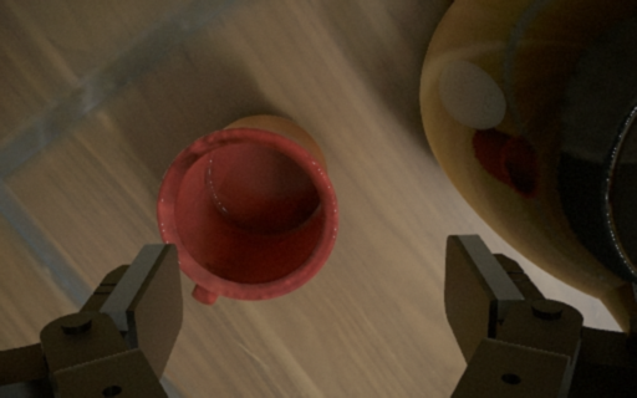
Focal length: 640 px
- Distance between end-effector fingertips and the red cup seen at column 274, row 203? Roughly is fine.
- About 10 inches.
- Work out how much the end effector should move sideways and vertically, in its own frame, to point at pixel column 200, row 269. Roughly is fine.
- Left 2 inches / down 3 inches.
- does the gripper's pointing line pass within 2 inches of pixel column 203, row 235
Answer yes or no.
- No.
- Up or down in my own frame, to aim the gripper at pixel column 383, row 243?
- Down.
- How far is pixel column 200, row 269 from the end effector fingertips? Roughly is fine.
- About 7 inches.
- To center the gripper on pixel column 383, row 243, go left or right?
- Right.
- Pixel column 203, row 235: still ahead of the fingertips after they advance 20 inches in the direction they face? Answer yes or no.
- No.
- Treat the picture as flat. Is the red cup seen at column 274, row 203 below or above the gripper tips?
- Above.
